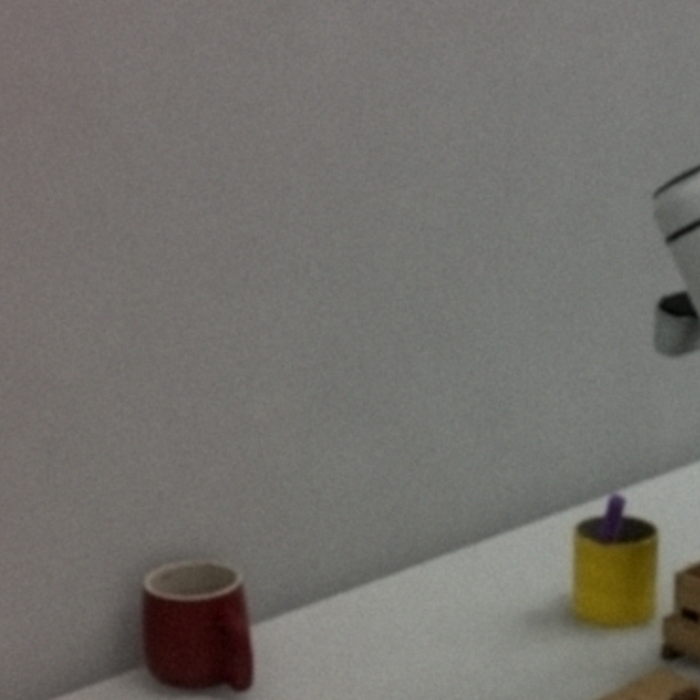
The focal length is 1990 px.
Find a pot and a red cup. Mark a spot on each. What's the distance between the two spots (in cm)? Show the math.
Pot: at (632, 576), depth ≈ 174.1 cm
Red cup: at (207, 612), depth ≈ 159.6 cm
Offset in the image plane ≈ 34.6 cm
Depth offset = 174.1 − 159.6 = 14.5 cm
Straight-line distance = √(offset in the image plane² + depth offset²) = √(34.6² + 14.5²) = 37.5 cm
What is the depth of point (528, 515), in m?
2.00
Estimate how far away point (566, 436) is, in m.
2.01
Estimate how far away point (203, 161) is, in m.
1.59
